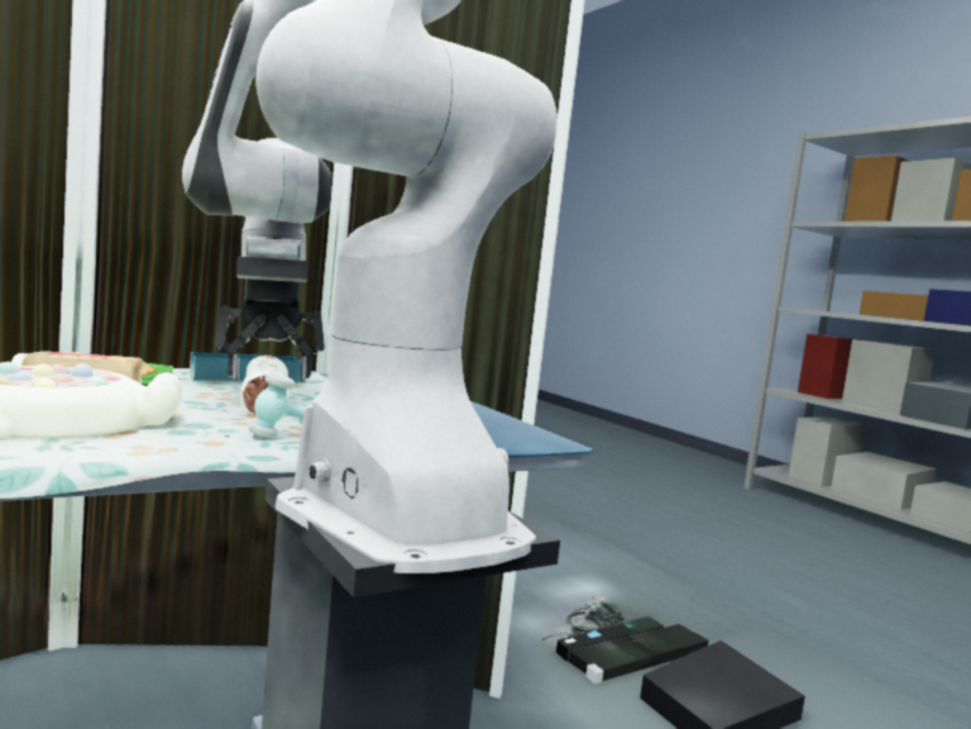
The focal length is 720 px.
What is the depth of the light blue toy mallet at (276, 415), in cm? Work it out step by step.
Real size ≈ 7.3 cm
Edge pixels: (269, 437), (290, 378)
Apparent size = sqrt((290 - 269)^2 + (437 - 378)^2) = 63 px
Distance from the camera = focal length * real size / apparent size = 720 * 7.3 / 63 = 83.4 cm
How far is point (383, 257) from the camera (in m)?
0.551
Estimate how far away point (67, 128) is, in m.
1.486
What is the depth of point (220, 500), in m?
1.659
